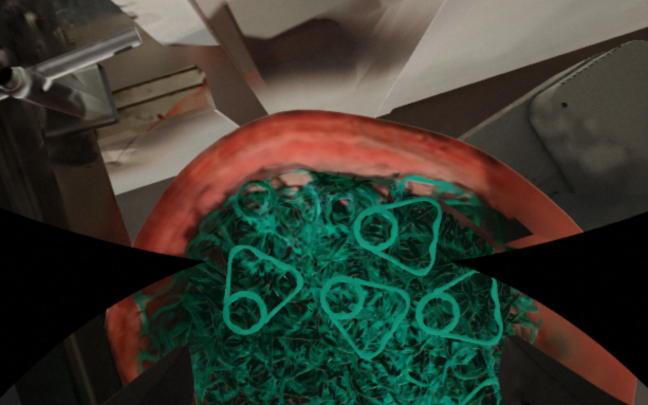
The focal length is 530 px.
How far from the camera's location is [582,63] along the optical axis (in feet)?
3.435

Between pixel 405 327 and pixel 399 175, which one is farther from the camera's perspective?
pixel 405 327

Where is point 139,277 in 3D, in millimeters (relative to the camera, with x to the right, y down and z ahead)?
(-6, 2, 17)

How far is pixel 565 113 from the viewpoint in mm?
926

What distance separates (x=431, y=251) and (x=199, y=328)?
203 millimetres

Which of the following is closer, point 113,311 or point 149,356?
point 113,311

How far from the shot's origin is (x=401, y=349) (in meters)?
0.403

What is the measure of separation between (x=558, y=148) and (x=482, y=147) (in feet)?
0.459

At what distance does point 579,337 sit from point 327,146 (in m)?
0.223

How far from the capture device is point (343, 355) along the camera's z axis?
0.421 metres

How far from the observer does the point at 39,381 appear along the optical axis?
0.902ft

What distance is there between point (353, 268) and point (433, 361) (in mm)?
105

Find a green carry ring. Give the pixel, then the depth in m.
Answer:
(360,293), 0.391 m

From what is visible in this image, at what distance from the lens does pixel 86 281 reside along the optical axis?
17 mm

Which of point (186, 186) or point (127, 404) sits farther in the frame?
point (186, 186)

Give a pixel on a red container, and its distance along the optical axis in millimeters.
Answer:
(247, 146), 380 millimeters

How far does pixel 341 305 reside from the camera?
406mm

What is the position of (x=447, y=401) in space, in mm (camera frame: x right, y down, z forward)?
(102, 164, 434)

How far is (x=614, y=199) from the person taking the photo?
80.4cm
